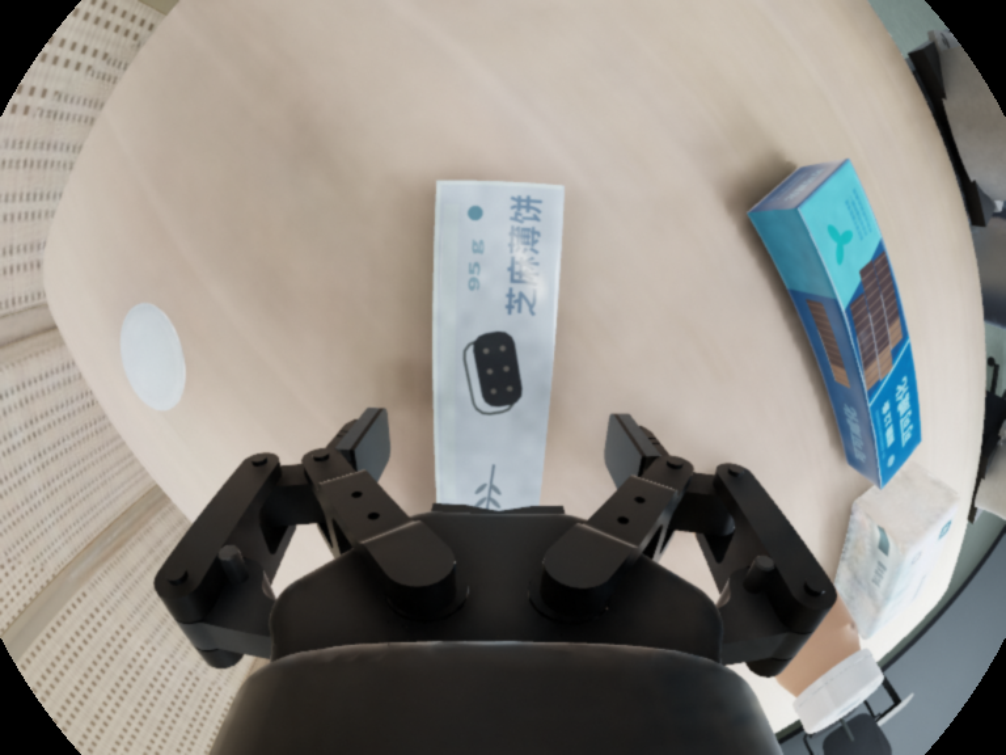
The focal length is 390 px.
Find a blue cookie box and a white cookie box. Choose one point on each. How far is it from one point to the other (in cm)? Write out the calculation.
Blue cookie box: at (846, 316), depth ≈ 13.8 cm
White cookie box: at (477, 408), depth ≈ 14.5 cm
Difference in the image plane ≈ 18.4 cm
Depth difference = 14.5 − 13.8 = 0.7 cm
Distance = √(difference in the image plane² + depth difference²) = √(18.4² + 0.7²) = 18.4 cm
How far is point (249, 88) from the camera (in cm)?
14.1
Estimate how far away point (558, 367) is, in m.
0.191
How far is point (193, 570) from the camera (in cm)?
5.3
